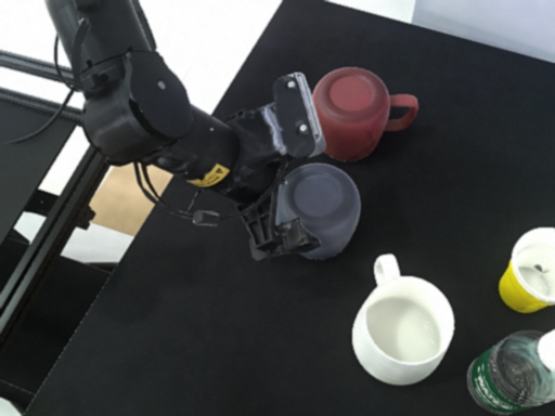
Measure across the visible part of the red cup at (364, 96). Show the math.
True size ≈ 9.7 cm
Edge pixels: (358, 68), (375, 147)
Apparent size = √((375 − 358)² + (147 − 68)²) = 81 px
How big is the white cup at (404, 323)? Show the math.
True size ≈ 11.2 cm
Edge pixels: (384, 382), (421, 278)
Apparent size = √((421 − 384)² + (382 − 278)²) = 110 px
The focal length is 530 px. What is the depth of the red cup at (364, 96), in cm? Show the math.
Depth = focal length × true size / apparent size = 530 × 9.7 / 81 = 63.5 cm
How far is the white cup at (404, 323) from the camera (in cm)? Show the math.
Depth = focal length × true size / apparent size = 530 × 11.2 / 110 = 54.0 cm
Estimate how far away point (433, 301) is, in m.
0.530
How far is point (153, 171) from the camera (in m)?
1.567
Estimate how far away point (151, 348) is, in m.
0.582
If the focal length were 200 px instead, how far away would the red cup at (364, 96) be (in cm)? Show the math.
Depth = focal length × true size / apparent size = 200 × 9.7 / 81 = 24.0 cm
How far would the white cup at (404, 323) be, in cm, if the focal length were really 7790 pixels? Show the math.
Depth = focal length × true size / apparent size = 7790 × 11.2 / 110 = 793.2 cm
